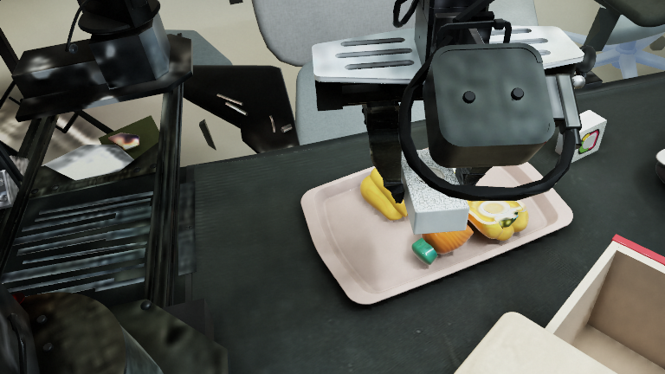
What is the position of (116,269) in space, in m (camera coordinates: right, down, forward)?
(-0.200, 0.077, 0.487)

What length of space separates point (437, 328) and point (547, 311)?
0.284 ft

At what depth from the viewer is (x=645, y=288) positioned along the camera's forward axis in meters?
0.32

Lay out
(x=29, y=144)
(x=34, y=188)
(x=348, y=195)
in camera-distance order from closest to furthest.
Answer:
(x=348, y=195) < (x=34, y=188) < (x=29, y=144)

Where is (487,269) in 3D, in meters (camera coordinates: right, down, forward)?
(0.130, 0.070, 0.442)

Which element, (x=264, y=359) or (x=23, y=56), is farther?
(x=23, y=56)

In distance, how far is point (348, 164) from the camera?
56.0 centimetres

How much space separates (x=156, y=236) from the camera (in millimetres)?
487

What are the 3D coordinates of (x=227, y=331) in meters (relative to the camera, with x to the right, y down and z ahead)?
(-0.085, 0.117, 0.426)

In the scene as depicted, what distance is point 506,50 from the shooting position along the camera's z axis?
0.22 metres

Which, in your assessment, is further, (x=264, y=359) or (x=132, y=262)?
(x=132, y=262)

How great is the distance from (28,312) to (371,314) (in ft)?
0.79

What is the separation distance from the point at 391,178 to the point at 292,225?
18.0 centimetres

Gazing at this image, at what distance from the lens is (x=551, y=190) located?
484 millimetres

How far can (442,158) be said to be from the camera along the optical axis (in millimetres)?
225

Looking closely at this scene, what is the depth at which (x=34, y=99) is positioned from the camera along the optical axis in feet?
2.23

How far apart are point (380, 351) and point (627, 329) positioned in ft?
0.56

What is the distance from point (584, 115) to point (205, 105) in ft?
2.50

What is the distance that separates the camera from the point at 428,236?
0.44 meters

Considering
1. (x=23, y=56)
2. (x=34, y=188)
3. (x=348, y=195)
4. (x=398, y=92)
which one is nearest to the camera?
(x=398, y=92)

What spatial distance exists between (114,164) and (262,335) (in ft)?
2.23

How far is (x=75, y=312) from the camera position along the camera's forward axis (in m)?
0.31
